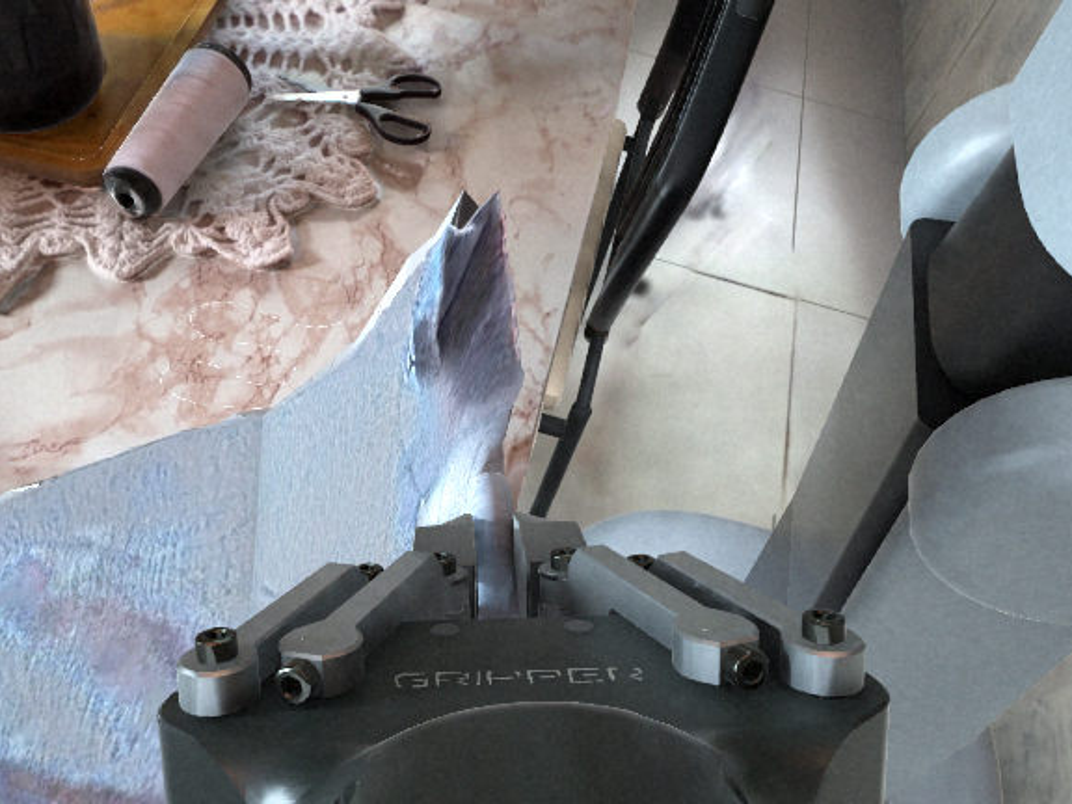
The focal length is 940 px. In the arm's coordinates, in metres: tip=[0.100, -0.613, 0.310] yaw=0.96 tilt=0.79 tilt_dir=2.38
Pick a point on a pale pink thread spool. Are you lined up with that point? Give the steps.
Pale pink thread spool: pixel (153, 144)
Going straight down, the gripper lands at: (406, 767)
Error right in the image ≈ -0.164 m
Error up in the image ≈ 0.361 m
Image right, in the arm's axes = (cos(yaw), sin(yaw)) = (cos(0.96), sin(0.96)) = (0.574, 0.819)
Image up, in the arm's axes = (-sin(yaw), cos(yaw)) = (-0.819, 0.574)
Move = error right × image right + error up × image up = -0.164 × (0.574, 0.819) + 0.361 × (-0.819, 0.574) = (-0.390, 0.073) m
Goal = tip + move = (0.100, -0.613) + (-0.390, 0.073) = (-0.290, -0.540) m
Distance to move = √((-0.390)² + 0.073²) = 0.397 m
Lined up (within 0.02 m)? 0.397 ≥ 0.02, so no
